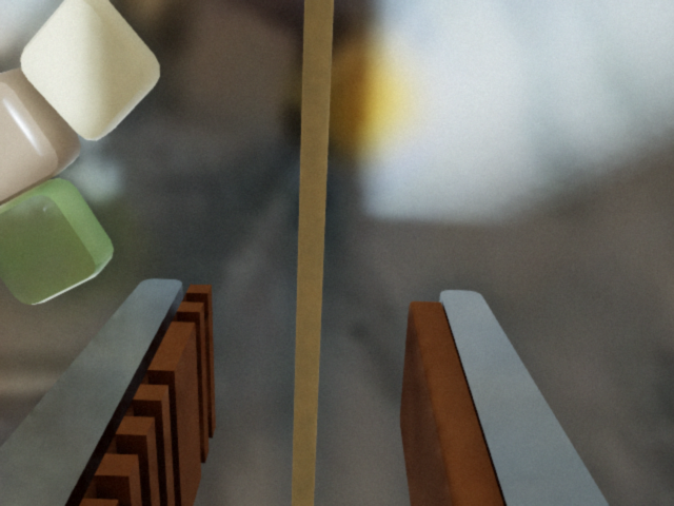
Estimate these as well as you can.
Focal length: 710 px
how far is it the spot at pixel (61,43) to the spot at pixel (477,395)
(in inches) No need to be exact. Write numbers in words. two inches
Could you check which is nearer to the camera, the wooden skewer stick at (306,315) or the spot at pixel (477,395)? the spot at pixel (477,395)
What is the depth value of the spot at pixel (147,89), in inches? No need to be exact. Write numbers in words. three inches
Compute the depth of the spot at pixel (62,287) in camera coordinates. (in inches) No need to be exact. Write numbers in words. three inches
